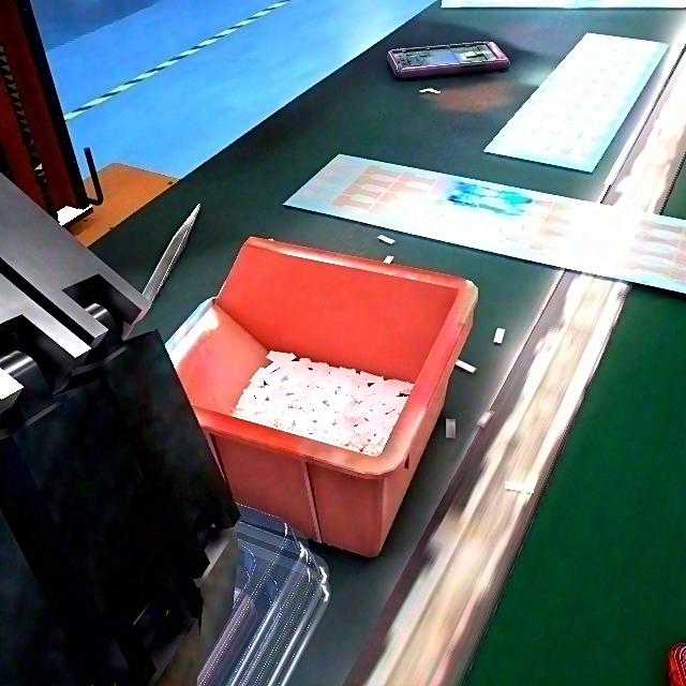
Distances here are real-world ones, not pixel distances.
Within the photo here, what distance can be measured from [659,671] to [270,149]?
52.3cm

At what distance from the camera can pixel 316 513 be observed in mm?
334

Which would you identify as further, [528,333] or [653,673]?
[528,333]

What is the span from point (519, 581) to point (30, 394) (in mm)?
253

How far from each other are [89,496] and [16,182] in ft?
3.774

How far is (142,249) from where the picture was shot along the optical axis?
1.836 ft

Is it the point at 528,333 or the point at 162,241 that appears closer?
the point at 528,333

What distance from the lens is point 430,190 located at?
605mm

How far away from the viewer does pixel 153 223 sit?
1.928ft

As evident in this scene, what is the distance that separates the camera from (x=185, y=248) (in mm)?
558

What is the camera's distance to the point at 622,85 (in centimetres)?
75.2

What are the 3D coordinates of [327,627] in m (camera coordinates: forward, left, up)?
(0.322, 0.007, -0.123)

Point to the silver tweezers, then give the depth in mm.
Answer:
(168, 255), 540 mm

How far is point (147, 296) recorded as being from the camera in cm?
50.7

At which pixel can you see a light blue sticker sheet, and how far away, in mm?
(579,241), 539 mm

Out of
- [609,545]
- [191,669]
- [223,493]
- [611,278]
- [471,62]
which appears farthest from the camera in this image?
[471,62]

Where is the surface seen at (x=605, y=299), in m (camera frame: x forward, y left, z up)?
(0.490, -0.172, 0.028)

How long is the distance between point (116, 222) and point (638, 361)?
3.562ft

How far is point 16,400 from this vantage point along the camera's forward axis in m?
0.156
